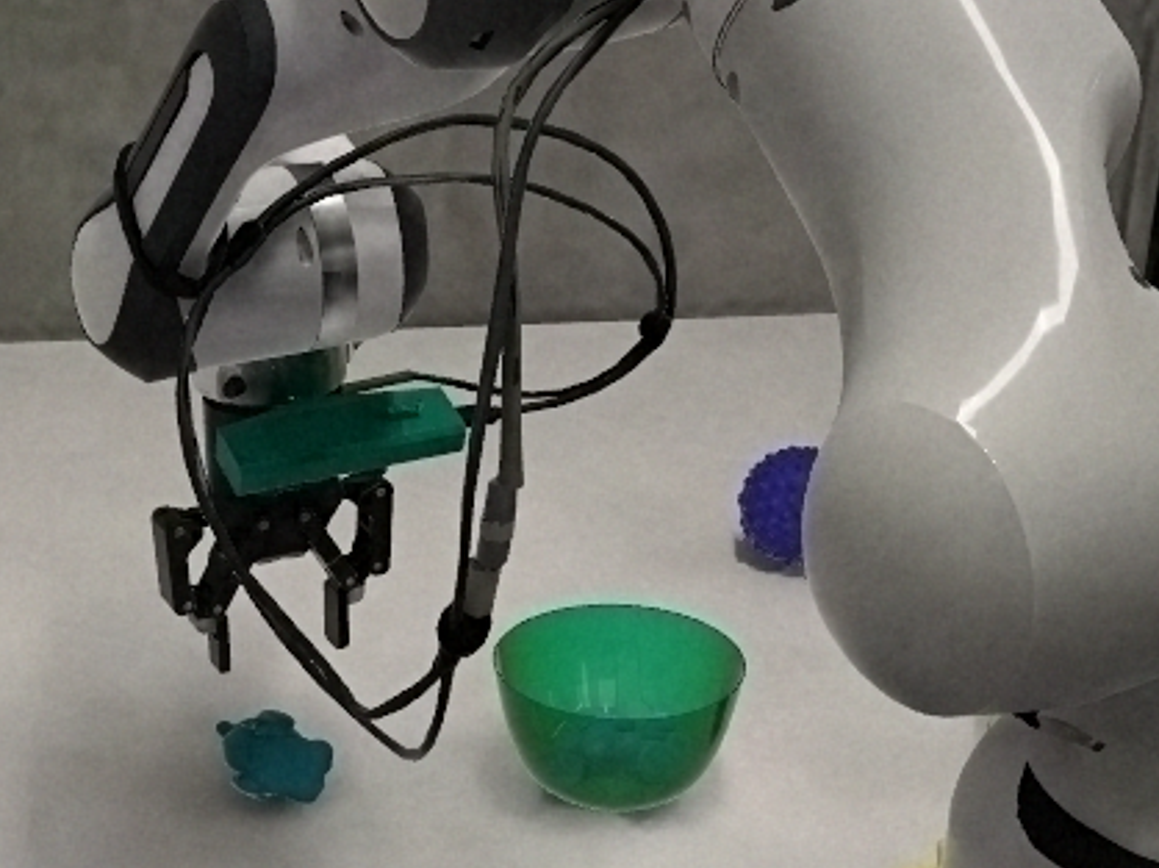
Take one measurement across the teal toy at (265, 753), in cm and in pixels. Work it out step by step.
True size ≈ 6.8 cm
Edge pixels: (221, 749), (332, 761)
Apparent size = √((332 - 221)² + (761 - 749)²) = 112 px
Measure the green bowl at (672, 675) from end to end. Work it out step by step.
True size ≈ 13.6 cm
Edge pixels: (502, 707), (734, 707)
Apparent size = 734 - 502 = 232 px
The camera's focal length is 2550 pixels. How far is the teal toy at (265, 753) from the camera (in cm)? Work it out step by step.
Depth = focal length · true size / apparent size = 2550 · 6.8 / 112 = 154.8 cm
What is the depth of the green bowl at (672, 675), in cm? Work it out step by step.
Depth = focal length · true size / apparent size = 2550 · 13.6 / 232 = 149.5 cm
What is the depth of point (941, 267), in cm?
73.9
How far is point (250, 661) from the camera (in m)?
1.722
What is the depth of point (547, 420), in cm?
208.4
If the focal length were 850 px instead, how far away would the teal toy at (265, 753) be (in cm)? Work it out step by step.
Depth = focal length · true size / apparent size = 850 · 6.8 / 112 = 51.6 cm
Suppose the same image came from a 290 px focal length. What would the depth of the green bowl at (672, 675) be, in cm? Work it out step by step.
Depth = focal length · true size / apparent size = 290 · 13.6 / 232 = 17.0 cm
